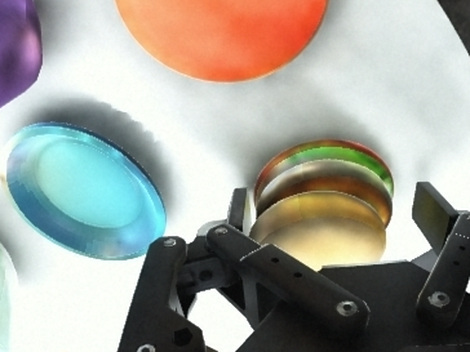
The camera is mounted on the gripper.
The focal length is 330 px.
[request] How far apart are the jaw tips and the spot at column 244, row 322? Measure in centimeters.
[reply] 17.4 cm
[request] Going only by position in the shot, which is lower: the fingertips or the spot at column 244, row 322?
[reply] The spot at column 244, row 322
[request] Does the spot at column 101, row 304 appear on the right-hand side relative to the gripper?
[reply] Nope
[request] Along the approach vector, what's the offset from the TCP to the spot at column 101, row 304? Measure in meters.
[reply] 0.035 m
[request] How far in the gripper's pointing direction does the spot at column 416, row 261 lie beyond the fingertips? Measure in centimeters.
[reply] 2.4 cm
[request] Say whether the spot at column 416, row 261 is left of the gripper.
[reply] Nope
